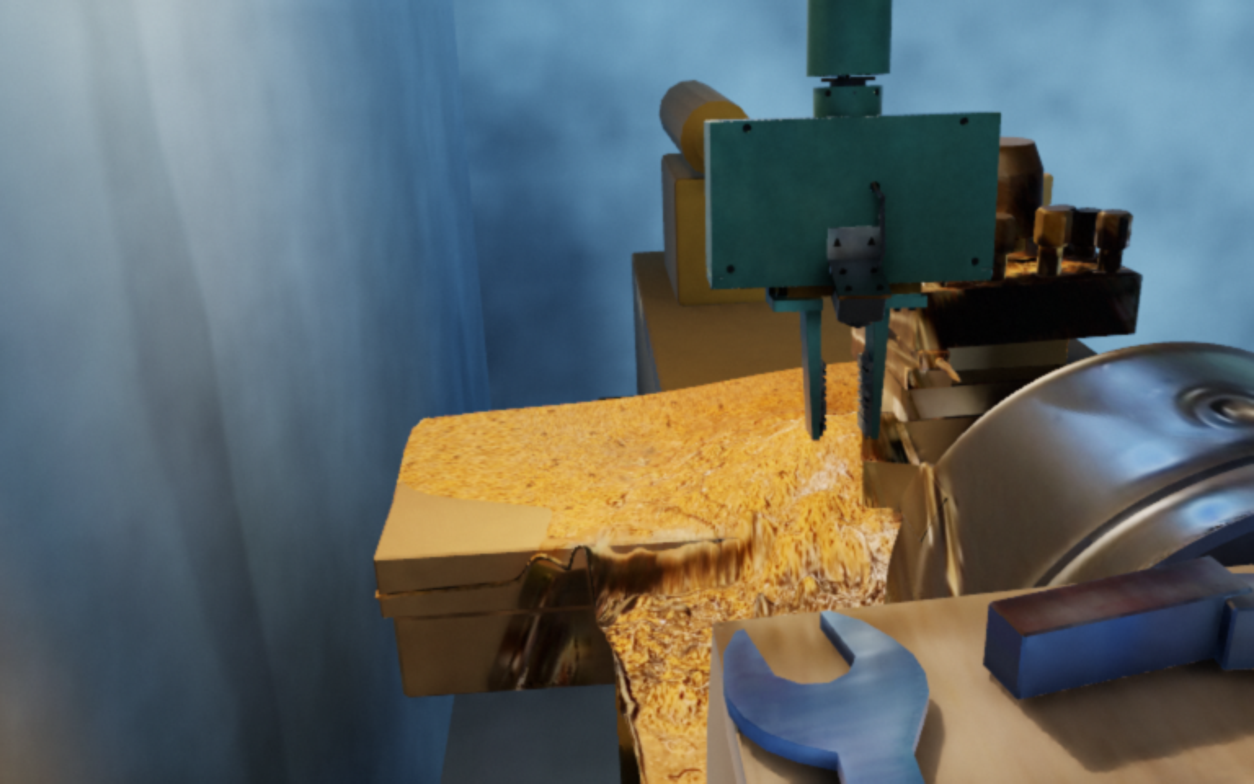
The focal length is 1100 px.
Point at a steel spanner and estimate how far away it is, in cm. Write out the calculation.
Location: (879, 706)
Edges: (723, 697), (929, 697)
Size in the image = 929 - 723 = 206 px
Physical size ~ 4.2 cm
Depth = focal length * physical size / size in the image = 1100 * 4.2 / 206 = 22.4 cm
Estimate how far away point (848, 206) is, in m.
0.576
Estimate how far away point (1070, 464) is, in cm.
42.4
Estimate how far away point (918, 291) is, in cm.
59.2
